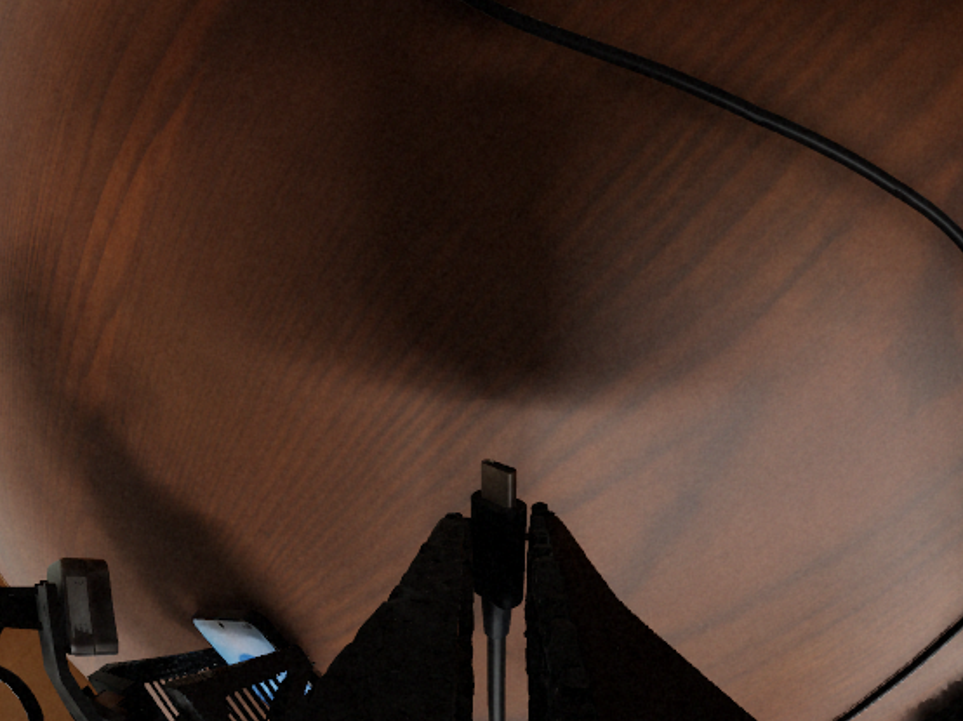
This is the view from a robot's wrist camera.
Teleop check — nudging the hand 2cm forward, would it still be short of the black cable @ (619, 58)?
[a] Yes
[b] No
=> a
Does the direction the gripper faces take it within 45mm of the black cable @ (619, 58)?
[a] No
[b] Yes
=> a
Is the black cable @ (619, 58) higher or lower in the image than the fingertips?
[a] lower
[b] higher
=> b
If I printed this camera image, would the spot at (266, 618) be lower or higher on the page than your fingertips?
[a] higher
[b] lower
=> b
